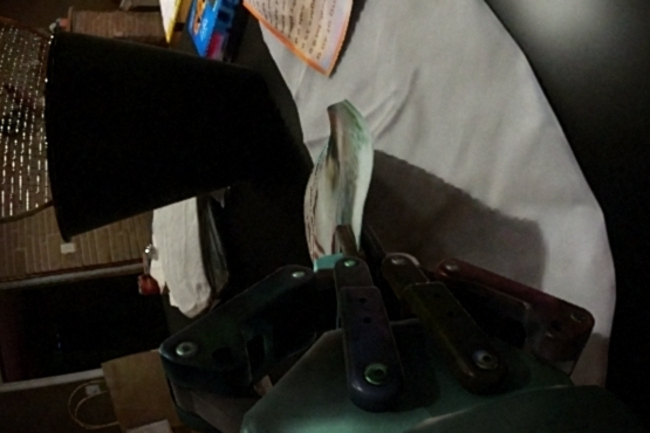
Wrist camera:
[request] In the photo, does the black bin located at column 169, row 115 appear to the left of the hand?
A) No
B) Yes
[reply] B
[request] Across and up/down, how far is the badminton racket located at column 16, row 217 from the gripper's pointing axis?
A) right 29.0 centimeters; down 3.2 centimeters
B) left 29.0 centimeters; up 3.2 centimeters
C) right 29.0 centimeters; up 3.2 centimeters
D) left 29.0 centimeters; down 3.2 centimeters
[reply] D
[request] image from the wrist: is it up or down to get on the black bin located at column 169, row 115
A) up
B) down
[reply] A
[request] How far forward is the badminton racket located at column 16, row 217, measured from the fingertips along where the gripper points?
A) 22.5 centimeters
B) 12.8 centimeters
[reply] B
